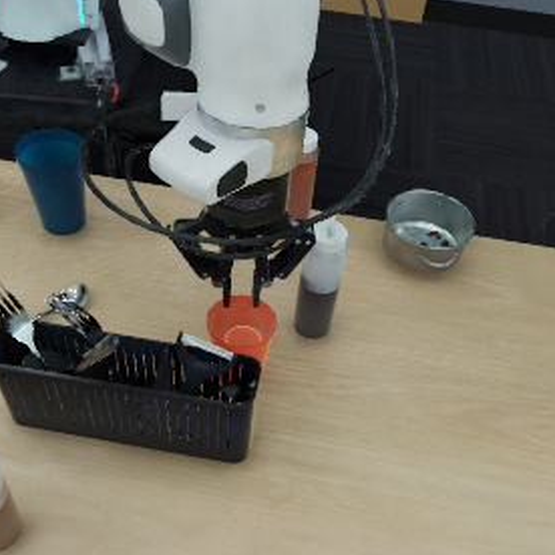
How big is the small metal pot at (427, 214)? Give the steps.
Actual span: about 12.5 cm
Edge pixels: (382, 231), (474, 231)
Apparent span = 474 - 382 = 92 px
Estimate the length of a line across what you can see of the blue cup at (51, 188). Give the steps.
Actual span: about 13.5 cm
Edge pixels: (46, 129), (56, 235)
Apparent span = sqrt((56 - 46)^2 + (235 - 129)^2) = 106 px
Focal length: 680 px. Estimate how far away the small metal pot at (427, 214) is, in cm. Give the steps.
Depth = focal length * actual span / apparent span = 680 * 12.5 / 92 = 92.4 cm
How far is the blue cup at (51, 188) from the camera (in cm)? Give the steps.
Depth = focal length * actual span / apparent span = 680 * 13.5 / 106 = 86.6 cm
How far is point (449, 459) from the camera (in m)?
0.733
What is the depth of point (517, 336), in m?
0.857
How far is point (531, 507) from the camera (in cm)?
70.3
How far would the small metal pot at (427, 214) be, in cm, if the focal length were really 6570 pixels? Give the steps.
Depth = focal length * actual span / apparent span = 6570 * 12.5 / 92 = 892.7 cm
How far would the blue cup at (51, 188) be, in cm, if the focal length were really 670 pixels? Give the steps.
Depth = focal length * actual span / apparent span = 670 * 13.5 / 106 = 85.3 cm
